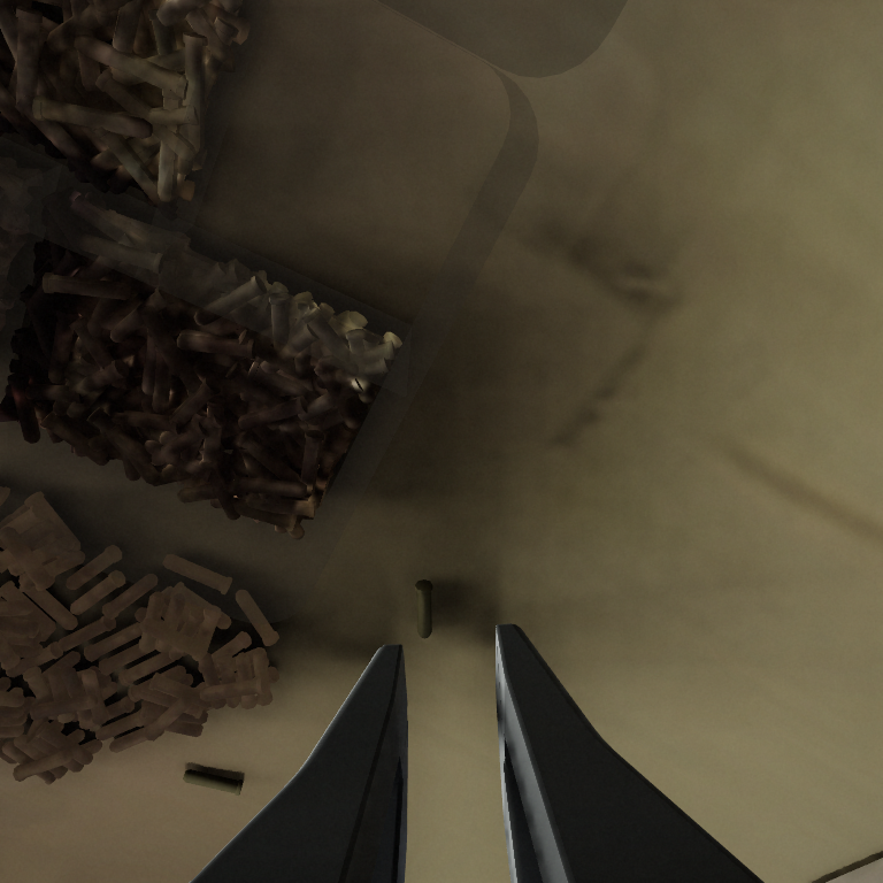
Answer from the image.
Cam-frame fingertip up/down to face the spot at (x=842, y=881) = Down.
the spot at (x=842, y=881) lateral side relative to the gripper = Right.
camera range to the spot at (x=842, y=881) = 0.15 m.
distance from fingertips to the spot at (x=73, y=653) = 0.06 m.
